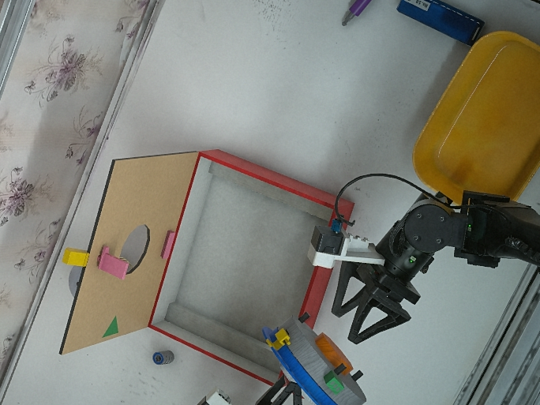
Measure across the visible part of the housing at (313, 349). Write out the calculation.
Real size ≈ 14.9 cm
Edge pixels: (286, 320), (363, 403)
Apparent size = √((363 − 286)² + (403 − 320)²) = 113 px
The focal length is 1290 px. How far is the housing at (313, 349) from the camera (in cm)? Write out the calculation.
Depth = focal length × real size / apparent size = 1290 × 14.9 / 113 = 170.1 cm
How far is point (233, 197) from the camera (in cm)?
205.7
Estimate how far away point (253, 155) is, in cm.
203.7
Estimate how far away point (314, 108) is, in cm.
197.7
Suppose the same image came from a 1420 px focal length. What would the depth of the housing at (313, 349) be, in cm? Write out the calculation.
Depth = focal length × real size / apparent size = 1420 × 14.9 / 113 = 187.2 cm
